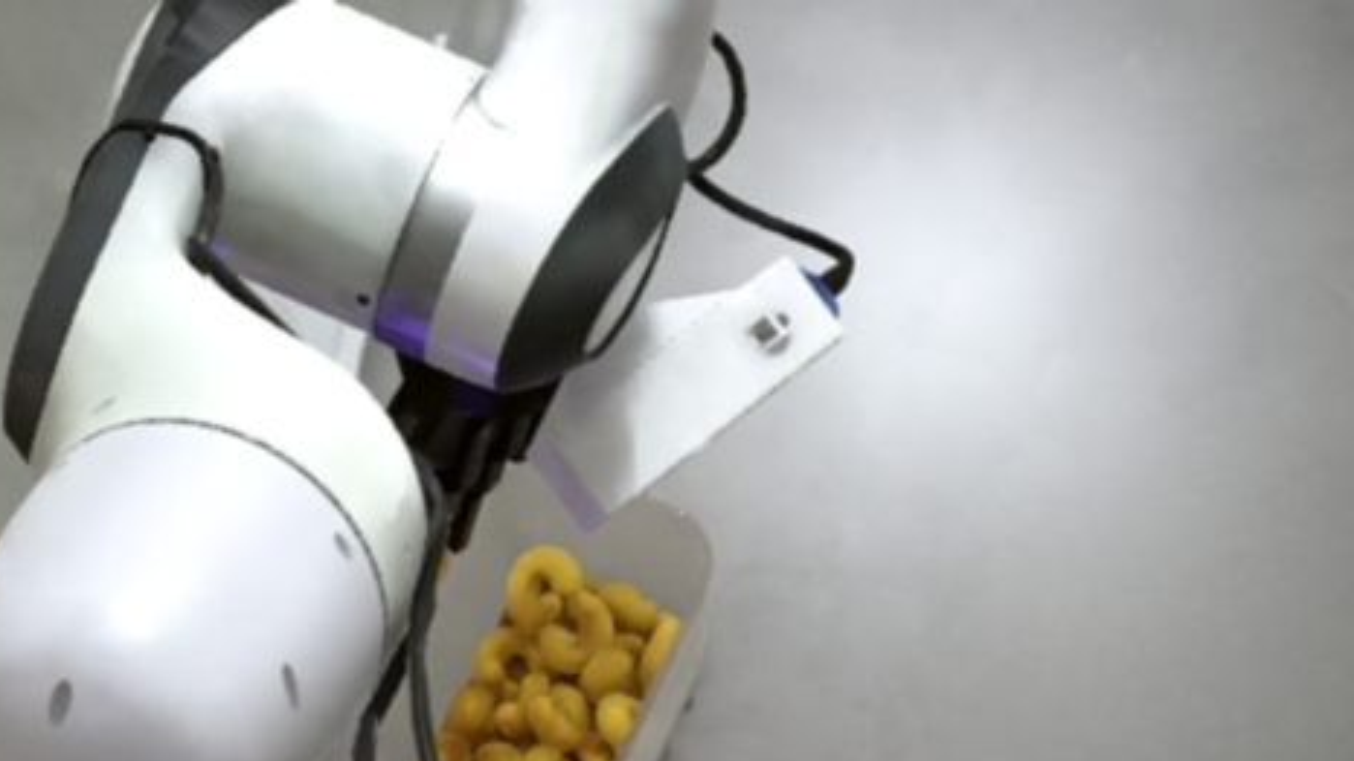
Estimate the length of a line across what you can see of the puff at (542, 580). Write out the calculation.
Real size: about 3.8 cm
Opposite edges: (511, 621), (565, 552)
Apparent size = sqrt((565 - 511)^2 + (621 - 552)^2) = 88 px
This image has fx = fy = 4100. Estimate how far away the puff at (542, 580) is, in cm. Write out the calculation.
Depth = focal length * real size / apparent size = 4100 * 3.8 / 88 = 177.0 cm
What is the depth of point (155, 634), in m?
1.05
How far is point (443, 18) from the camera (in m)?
1.90
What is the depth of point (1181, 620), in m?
1.79
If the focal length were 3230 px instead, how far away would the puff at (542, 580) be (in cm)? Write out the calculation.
Depth = focal length * real size / apparent size = 3230 * 3.8 / 88 = 139.5 cm
